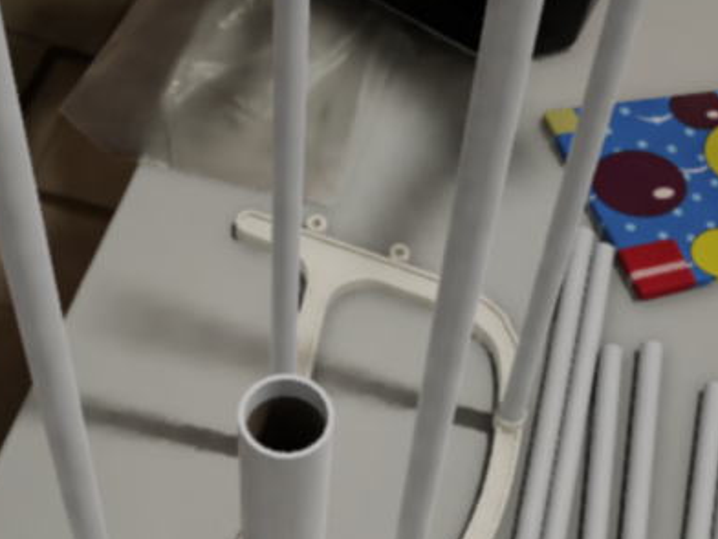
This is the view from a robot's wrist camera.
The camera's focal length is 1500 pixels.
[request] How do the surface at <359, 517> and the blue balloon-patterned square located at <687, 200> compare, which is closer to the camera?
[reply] the surface at <359, 517>
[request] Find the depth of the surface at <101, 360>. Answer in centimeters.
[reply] about 74.8 centimetres
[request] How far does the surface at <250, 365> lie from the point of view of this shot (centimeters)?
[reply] about 75.1 centimetres
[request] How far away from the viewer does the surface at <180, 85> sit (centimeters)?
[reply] about 84.3 centimetres
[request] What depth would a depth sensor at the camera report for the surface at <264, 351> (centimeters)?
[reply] about 75.7 centimetres
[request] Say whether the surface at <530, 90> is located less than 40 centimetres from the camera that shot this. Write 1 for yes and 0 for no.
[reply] 0
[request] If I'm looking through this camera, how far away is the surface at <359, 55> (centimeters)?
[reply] about 86.5 centimetres
